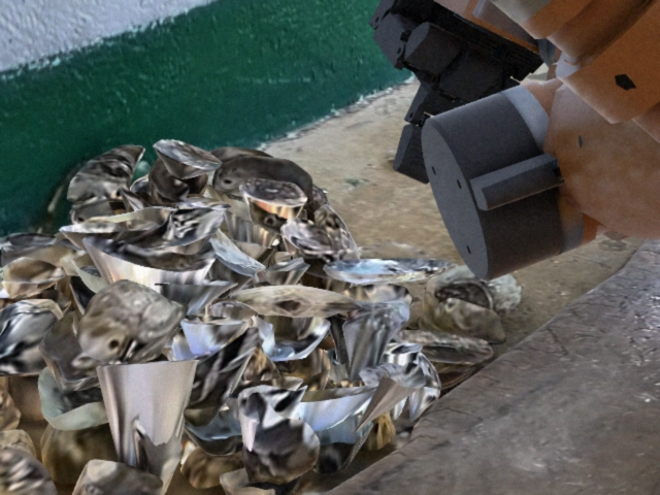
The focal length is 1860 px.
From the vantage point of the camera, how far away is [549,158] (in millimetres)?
781

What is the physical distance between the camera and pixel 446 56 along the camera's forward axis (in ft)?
3.478

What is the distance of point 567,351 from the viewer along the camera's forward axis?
0.998 m

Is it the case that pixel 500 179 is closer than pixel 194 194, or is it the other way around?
pixel 500 179

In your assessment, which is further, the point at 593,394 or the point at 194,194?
the point at 194,194

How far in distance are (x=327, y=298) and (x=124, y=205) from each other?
317 mm

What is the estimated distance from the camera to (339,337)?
94.6 centimetres

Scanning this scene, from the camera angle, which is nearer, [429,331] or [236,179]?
[429,331]

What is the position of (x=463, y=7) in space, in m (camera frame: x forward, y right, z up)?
(0.986, 0.071, 0.127)

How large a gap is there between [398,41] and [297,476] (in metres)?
0.311

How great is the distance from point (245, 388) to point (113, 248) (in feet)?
0.331

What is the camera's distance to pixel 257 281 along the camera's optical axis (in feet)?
3.391

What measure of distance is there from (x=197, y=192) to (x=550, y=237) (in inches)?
17.11

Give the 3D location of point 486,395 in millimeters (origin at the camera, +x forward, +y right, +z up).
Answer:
(952, 80, -76)

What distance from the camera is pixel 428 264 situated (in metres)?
1.043

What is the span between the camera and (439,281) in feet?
3.525

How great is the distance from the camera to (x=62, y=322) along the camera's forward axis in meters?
0.905

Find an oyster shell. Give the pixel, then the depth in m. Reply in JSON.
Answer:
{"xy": [319, 418], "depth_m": 0.883}
